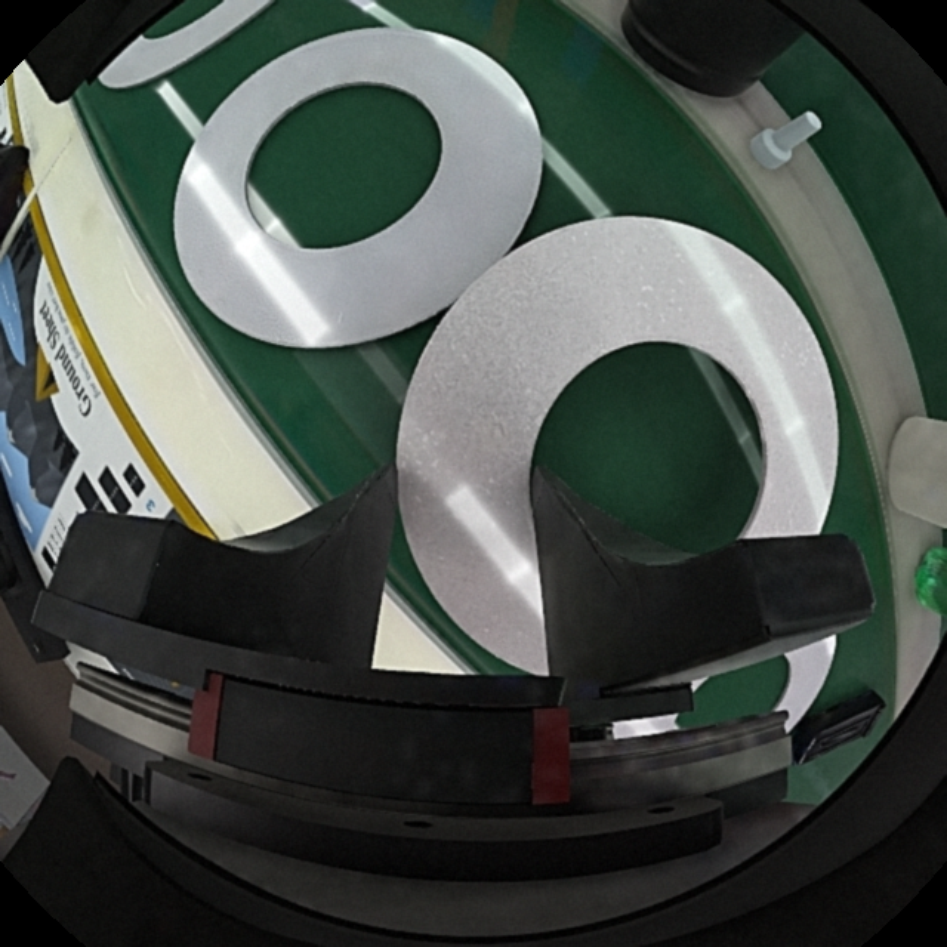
Q: The gripper needs to line up with the small white nozzle cap at (774, 142); what side-to-side move does that take in cm? Answer in JSON. Count right as positive.
A: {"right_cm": 16.4}
Q: How far forward is the small white nozzle cap at (774, 142), measured from the fingertips along where the gripper points in cm? Answer in JSON.
A: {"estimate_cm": 14.7}
